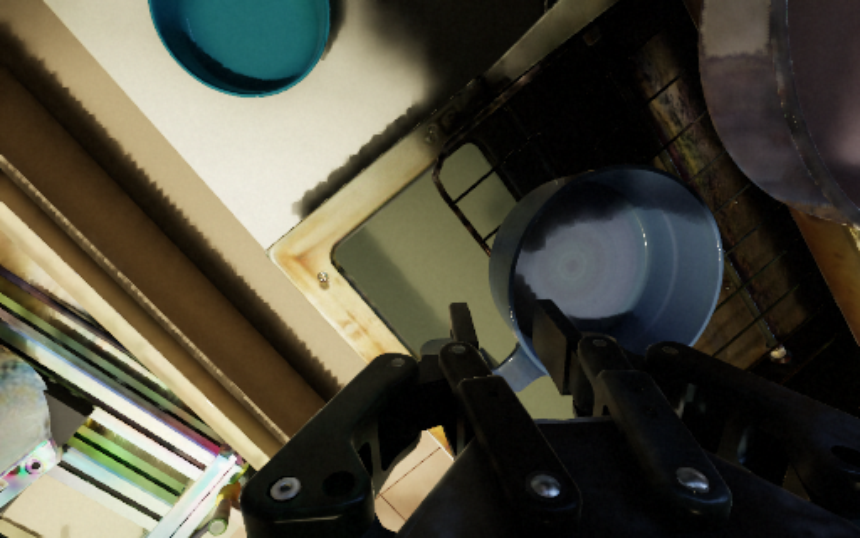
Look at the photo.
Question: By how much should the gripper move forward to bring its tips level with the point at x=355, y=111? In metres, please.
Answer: Something like 0.21 metres.

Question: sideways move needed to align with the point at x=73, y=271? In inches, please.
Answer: Just about 13 inches to the left.

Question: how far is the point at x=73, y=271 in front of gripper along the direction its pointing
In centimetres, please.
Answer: Looks like 21 centimetres.

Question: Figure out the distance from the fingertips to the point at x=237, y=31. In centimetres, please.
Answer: 30 centimetres, roughly.

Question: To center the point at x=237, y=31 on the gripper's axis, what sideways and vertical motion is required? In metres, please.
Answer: The in-plane displacement from the gripper axis to the point at x=237, y=31 amounts to 0.16 metres to the left and 0.15 metres up.

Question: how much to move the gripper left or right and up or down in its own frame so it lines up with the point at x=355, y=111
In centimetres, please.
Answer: Move the gripper 8 centimetres to the left and 9 centimetres up.

